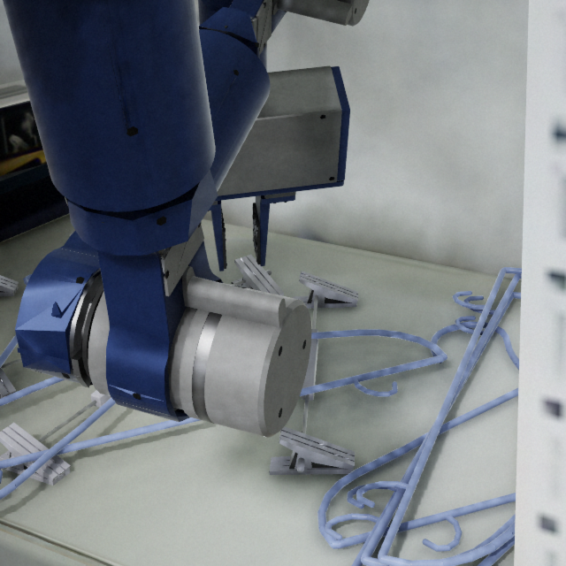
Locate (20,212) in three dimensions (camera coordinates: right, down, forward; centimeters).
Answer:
(-26.4, -7.1, 124.7)

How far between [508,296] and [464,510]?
0.293m

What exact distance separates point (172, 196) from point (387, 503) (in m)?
0.365

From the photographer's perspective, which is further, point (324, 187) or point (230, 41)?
point (324, 187)

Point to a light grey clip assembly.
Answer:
[309,460]

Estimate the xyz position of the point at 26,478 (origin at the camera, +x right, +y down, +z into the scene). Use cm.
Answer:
(-16.7, 12.6, 80.1)

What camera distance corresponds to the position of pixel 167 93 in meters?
0.440

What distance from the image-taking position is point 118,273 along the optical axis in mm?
514

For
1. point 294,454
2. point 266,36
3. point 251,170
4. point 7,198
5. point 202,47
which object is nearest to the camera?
point 202,47

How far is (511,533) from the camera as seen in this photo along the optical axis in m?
0.722

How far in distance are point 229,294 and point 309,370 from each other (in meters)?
0.408

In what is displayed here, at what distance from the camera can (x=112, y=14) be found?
409 mm

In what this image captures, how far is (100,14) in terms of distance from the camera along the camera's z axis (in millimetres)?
408

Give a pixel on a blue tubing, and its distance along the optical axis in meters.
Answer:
(348, 332), 0.971 meters

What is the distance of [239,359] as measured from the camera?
52.3 centimetres

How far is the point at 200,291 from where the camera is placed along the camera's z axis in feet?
1.731

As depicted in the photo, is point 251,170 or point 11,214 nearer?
point 251,170

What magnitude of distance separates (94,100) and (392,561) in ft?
1.231

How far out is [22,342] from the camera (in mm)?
559
